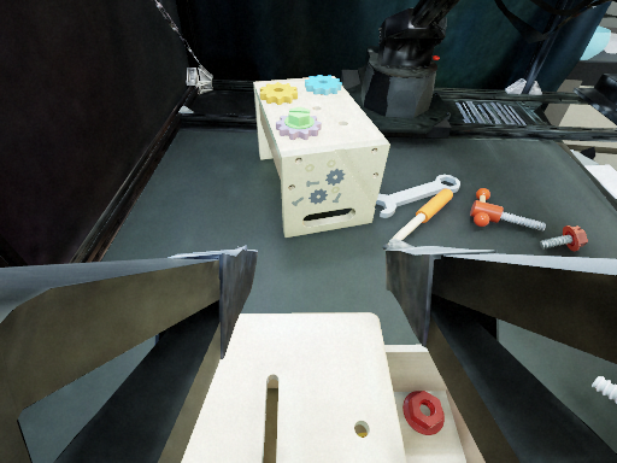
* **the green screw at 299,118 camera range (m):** 0.371
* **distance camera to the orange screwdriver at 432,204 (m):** 0.471
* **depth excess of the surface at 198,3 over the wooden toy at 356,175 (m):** 0.269
